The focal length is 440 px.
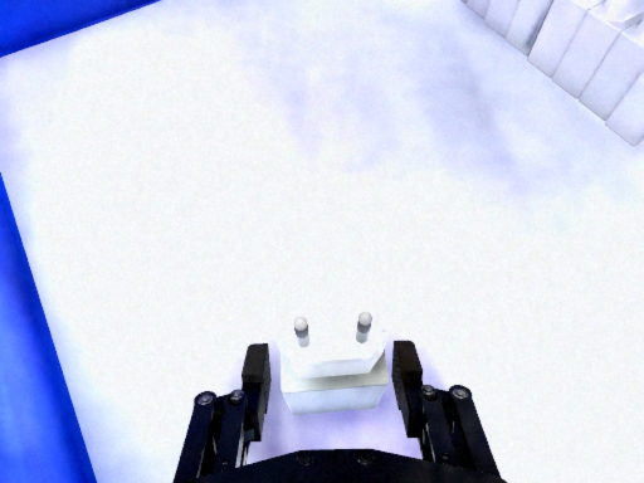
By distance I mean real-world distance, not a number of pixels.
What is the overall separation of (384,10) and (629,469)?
318mm

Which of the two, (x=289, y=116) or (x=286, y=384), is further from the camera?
(x=289, y=116)

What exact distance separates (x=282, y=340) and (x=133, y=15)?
0.311 m

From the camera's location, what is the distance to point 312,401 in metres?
0.165

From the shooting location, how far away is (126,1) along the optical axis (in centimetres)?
33.6

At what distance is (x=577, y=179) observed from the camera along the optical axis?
0.250 meters

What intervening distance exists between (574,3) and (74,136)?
12.15 inches

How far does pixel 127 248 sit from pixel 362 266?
0.124m

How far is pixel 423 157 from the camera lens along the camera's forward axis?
26.0cm

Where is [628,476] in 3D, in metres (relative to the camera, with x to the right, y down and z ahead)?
(0.123, 0.094, 0.176)

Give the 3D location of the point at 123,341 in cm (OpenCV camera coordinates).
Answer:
(-9.3, 4.7, 20.7)

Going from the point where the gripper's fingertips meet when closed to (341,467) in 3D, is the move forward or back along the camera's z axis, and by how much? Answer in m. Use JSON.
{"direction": "back", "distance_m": 0.054}

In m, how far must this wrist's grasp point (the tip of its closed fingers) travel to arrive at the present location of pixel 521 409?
0.087

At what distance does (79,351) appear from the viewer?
0.673ft

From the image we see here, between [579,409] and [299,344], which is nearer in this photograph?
[299,344]

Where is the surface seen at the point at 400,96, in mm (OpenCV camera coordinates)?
(51, -95, 286)

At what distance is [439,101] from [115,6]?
25.4 centimetres

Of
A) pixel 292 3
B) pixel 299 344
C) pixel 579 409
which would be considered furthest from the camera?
pixel 292 3

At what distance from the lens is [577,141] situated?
264mm

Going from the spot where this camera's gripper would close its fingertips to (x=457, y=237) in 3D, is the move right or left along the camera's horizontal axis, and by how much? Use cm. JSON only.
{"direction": "right", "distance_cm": 6.8}

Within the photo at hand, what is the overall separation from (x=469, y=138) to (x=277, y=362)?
0.174 metres

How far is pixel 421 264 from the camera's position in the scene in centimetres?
22.5

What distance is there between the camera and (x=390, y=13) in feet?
1.084

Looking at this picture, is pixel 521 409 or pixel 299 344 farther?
pixel 521 409

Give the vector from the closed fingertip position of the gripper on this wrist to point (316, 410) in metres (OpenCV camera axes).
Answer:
(-0.006, 0.021, 0.012)

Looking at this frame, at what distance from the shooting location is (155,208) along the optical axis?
0.245m

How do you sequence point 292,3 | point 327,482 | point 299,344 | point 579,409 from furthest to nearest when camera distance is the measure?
1. point 292,3
2. point 579,409
3. point 299,344
4. point 327,482
